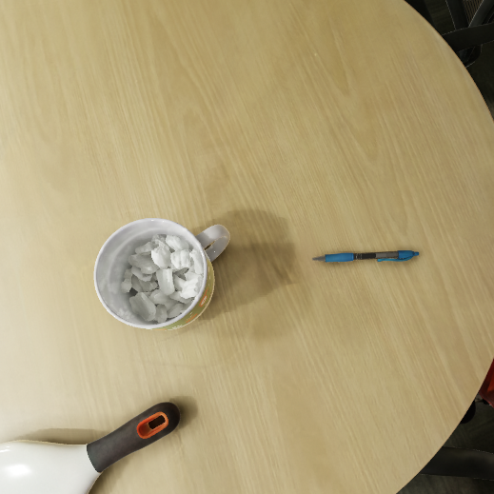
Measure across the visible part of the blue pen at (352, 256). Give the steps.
Physical size ≈ 13.7 cm
Edge pixels: (313, 257), (417, 255)
Size in the image = √((417 − 313)² + (257 − 255)²) = 104 px
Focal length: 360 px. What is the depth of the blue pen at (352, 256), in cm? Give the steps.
Depth = focal length × physical size ÷ size in the image = 360 × 13.7 ÷ 104 = 47.4 cm
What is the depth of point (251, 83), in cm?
51.2
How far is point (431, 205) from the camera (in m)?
0.485
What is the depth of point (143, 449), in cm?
43.0
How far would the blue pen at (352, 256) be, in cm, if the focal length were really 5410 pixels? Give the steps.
Depth = focal length × physical size ÷ size in the image = 5410 × 13.7 ÷ 104 = 712.7 cm
